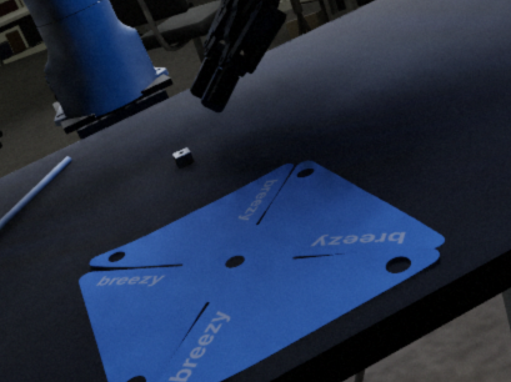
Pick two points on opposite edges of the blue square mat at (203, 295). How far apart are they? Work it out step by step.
Physical size ~ 21.0 cm
Edge pixels: (98, 348), (389, 203)
Apparent size = sqrt((389 - 98)**2 + (348 - 203)**2) = 325 px
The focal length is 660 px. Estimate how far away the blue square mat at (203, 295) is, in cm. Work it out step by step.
Depth = focal length * physical size / apparent size = 660 * 21.0 / 325 = 42.6 cm
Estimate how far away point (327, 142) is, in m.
0.560
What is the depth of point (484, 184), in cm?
41.3
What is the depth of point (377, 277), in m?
0.369
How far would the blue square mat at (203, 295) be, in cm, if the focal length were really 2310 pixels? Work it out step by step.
Depth = focal length * physical size / apparent size = 2310 * 21.0 / 325 = 149.3 cm
